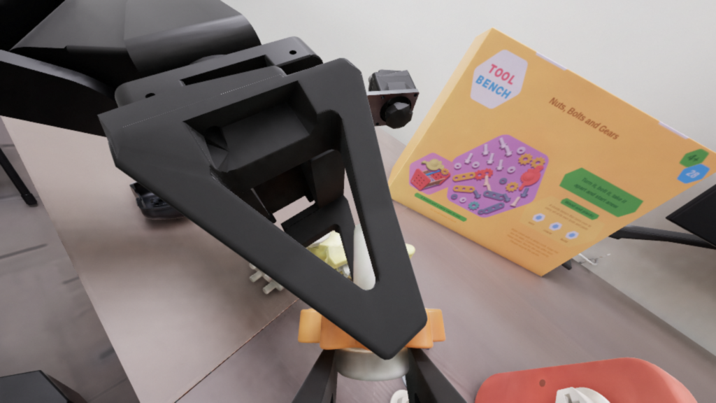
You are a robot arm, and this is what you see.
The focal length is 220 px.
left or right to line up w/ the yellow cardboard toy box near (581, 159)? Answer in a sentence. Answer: Relative to the gripper, the yellow cardboard toy box near (581, 159) is on the right.
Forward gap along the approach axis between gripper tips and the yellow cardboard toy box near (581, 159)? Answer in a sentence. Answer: The forward offset of the yellow cardboard toy box near (581, 159) from the gripper's fingertips along the gripper's pointing direction is 0.278 metres.
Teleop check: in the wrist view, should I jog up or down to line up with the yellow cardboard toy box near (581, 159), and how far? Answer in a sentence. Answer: To line the gripper up with the yellow cardboard toy box near (581, 159) in its own frame, it must move 0.064 metres up.
